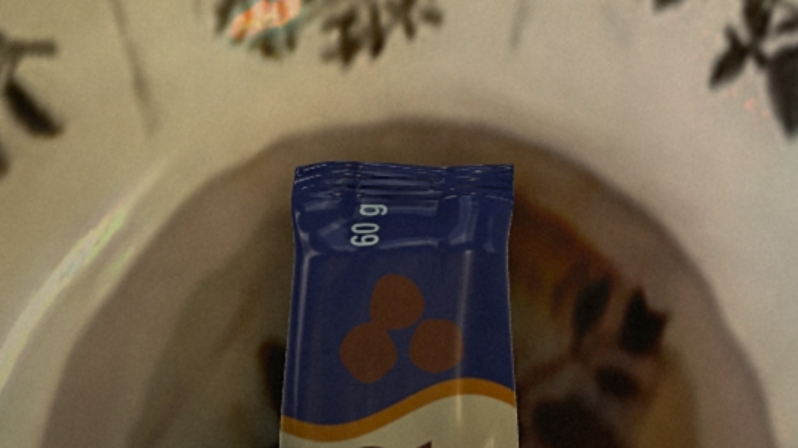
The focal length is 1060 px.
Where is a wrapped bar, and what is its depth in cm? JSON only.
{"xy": [377, 350], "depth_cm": 18.2}
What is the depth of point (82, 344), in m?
0.219
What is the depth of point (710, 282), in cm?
23.2
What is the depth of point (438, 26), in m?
0.250
